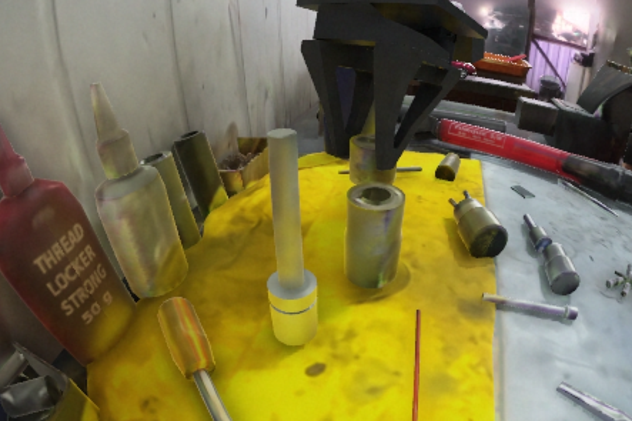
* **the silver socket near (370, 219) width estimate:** 3.1cm
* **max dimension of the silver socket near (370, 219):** 6.0cm
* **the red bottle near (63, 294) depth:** 12.8cm
